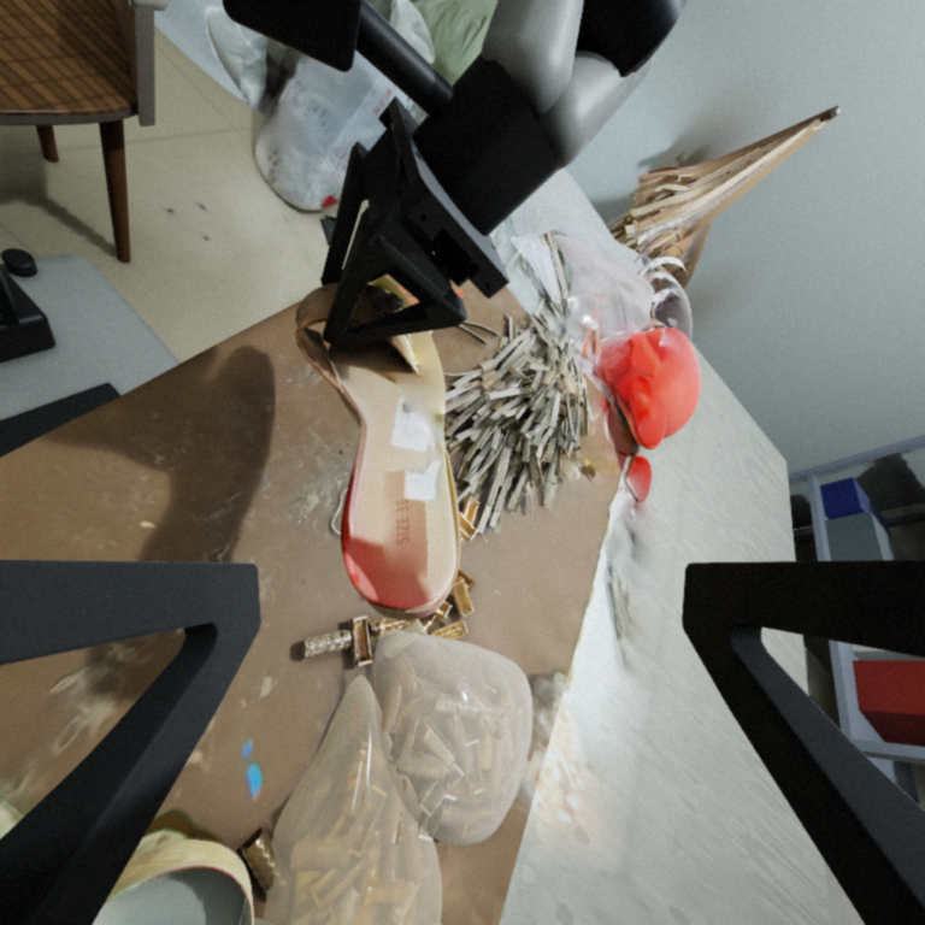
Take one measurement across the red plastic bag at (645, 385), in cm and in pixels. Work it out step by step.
Real size ≈ 17.3 cm
Opposite edges: (613, 402), (697, 358)
Apparent size = √((697 − 613)² + (402 − 358)²) = 95 px
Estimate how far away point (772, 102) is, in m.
1.323
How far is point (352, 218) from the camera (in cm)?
23.5
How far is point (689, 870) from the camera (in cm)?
43.1
